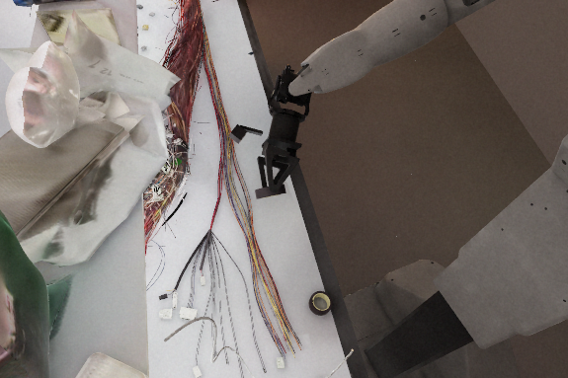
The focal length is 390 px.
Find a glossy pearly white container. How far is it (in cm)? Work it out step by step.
Pixel: (44, 83)
Edges: (24, 67), (65, 133)
Size in pixels = sqrt((65 - 24)**2 + (133 - 67)**2) = 78 px
Actual size ~ 10.3 cm
Distance from the camera = focal length * actual size / size in pixels = 390 * 10.3 / 78 = 51.5 cm
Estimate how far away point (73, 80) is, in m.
0.583
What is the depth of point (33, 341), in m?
0.343
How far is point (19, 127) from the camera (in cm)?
49.2
